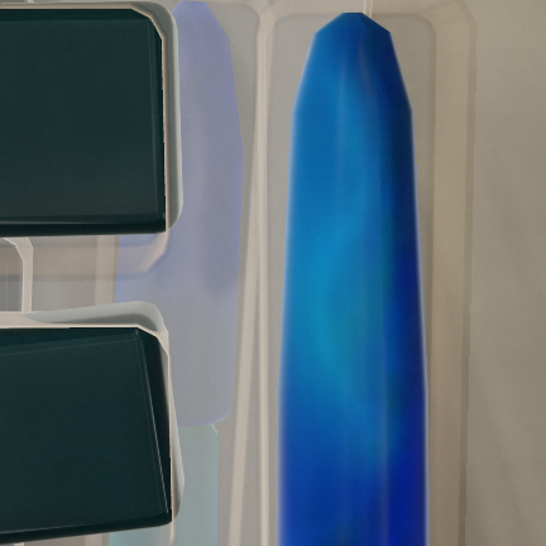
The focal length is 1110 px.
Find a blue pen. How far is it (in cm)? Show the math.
Position in the image: (326, 465)
Edges: (283, 279), (422, 279)
Size in pixels = 422 − 283 = 139 px
Real size ≈ 1.2 cm
Distance from the camera = focal length × real size ÷ size in pixels = 1110 × 1.2 ÷ 139 = 9.6 cm
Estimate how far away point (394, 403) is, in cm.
9.7
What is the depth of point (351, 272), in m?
0.095
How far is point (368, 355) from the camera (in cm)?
9.6
